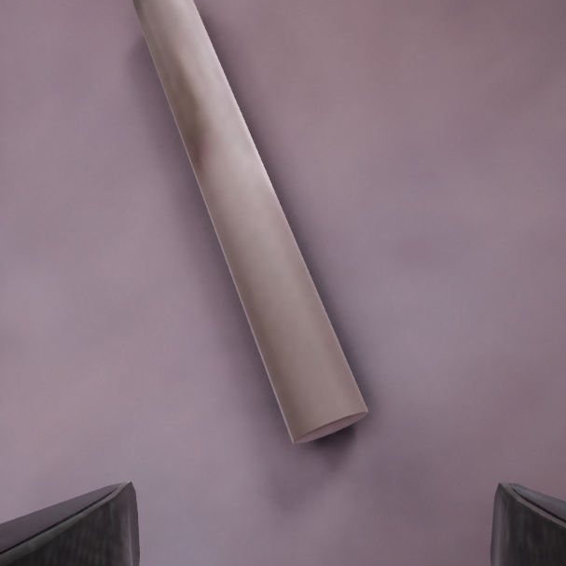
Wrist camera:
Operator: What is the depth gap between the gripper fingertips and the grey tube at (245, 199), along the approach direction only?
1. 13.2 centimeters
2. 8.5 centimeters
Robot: 1. 13.2 centimeters
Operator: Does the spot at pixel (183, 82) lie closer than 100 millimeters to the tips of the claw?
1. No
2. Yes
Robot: 1. No
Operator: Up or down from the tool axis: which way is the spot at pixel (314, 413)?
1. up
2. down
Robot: 2. down
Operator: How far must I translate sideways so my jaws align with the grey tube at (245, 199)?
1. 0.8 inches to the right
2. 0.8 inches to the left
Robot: 2. 0.8 inches to the left
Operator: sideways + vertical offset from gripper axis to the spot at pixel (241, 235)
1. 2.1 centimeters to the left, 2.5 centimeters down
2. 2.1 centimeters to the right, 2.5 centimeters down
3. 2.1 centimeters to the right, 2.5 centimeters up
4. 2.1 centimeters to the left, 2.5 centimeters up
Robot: 4. 2.1 centimeters to the left, 2.5 centimeters up
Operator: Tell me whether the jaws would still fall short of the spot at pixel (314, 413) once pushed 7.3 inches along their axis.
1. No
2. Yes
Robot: 1. No
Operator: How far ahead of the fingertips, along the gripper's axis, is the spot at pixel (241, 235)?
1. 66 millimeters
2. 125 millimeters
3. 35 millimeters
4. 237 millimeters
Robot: 2. 125 millimeters
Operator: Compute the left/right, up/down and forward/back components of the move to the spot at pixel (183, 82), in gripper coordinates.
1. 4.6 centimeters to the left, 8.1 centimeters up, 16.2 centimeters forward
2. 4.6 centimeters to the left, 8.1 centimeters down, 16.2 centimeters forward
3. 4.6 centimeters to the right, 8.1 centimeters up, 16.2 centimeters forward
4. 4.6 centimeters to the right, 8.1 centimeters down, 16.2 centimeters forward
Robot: 1. 4.6 centimeters to the left, 8.1 centimeters up, 16.2 centimeters forward
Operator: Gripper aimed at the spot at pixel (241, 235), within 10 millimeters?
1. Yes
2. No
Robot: 2. No
